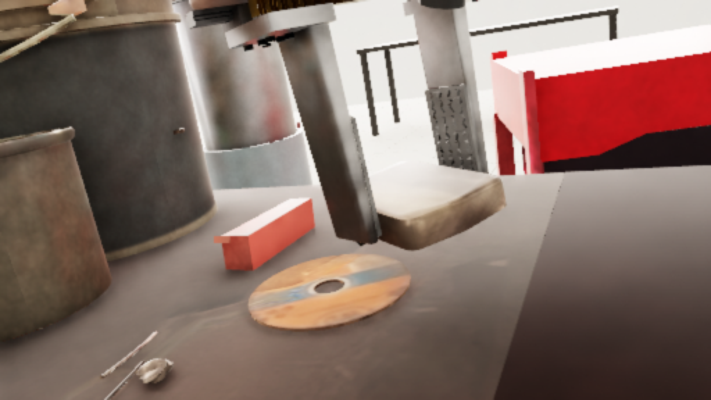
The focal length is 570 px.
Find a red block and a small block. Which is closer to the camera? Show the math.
Red block: pixel (279, 227), depth ≈ 38.8 cm
Small block: pixel (427, 218), depth ≈ 21.8 cm
Comparison: 21.8 < 38.8
Closer to the camera: small block
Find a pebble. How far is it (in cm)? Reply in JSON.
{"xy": [152, 367], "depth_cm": 25.5}
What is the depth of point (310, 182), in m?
0.976
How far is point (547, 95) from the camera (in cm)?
65.2
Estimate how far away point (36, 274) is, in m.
0.324
